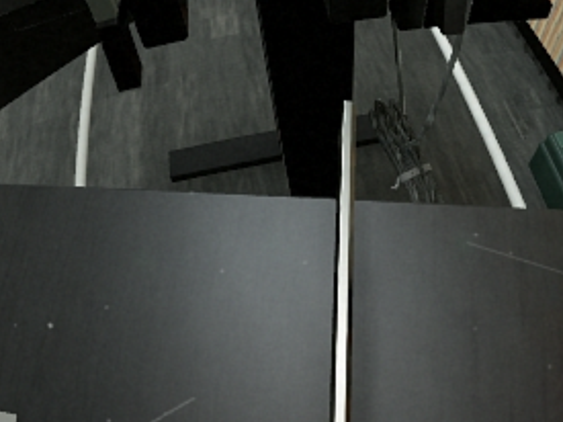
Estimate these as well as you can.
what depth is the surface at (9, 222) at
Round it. 18 cm
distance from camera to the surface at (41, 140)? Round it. 148 cm
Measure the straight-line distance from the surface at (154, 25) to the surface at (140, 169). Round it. 109 cm
